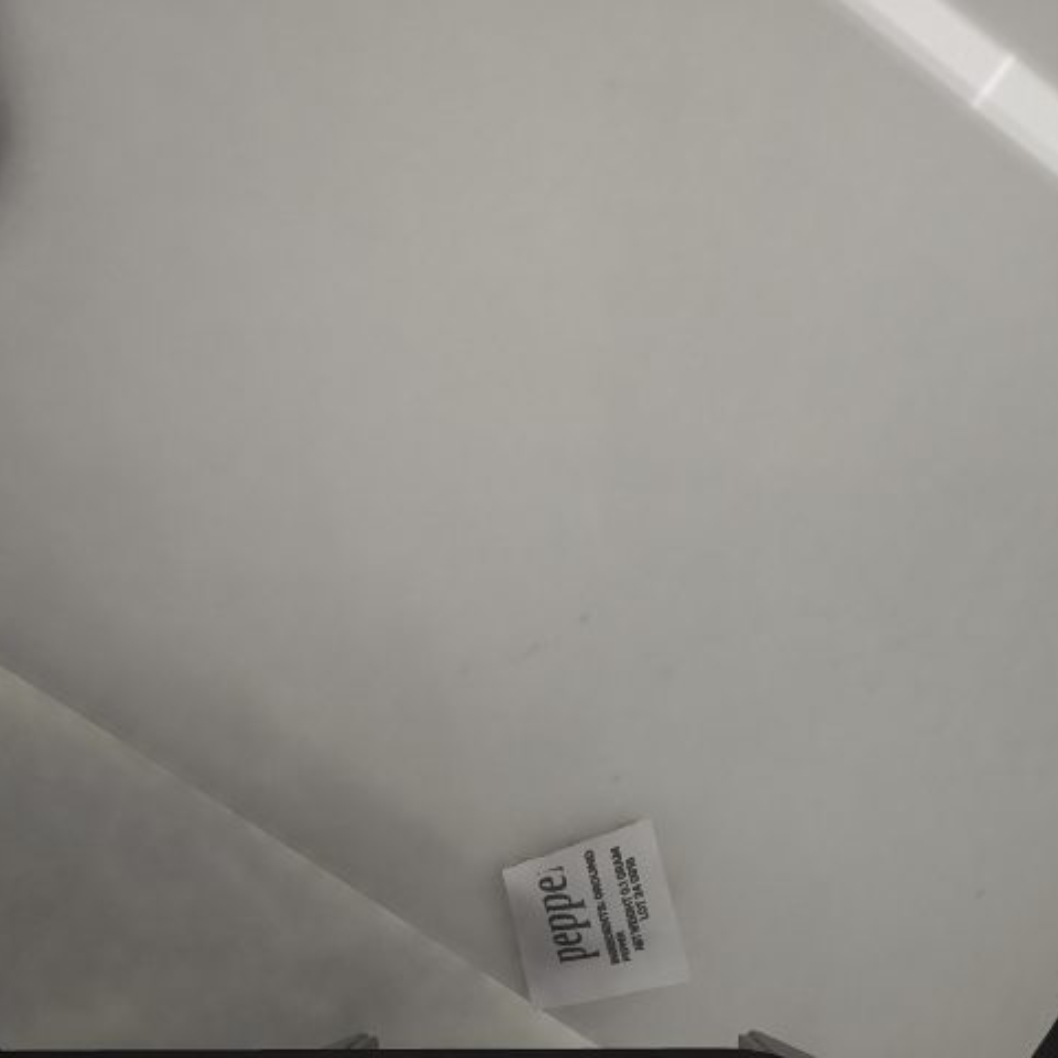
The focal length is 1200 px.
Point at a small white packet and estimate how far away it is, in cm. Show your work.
Location: (591, 911)
Edges: (518, 938), (670, 899)
Size in the image = √((670 - 518)² + (938 - 899)²) = 157 px
True size ≈ 2.5 cm
Distance from the camera = focal length × true size / size in the image = 1200 × 2.5 / 157 = 19.1 cm
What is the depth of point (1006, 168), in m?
0.17
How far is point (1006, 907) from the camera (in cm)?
19.5
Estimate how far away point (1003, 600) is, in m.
0.18
